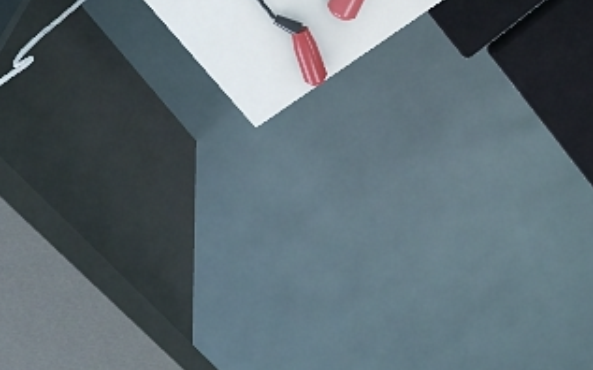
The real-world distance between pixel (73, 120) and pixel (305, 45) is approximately 547 millimeters.
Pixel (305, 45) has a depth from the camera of 852 millimeters.
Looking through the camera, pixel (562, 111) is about 1326 millimeters away.
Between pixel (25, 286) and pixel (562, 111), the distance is 838 millimeters.
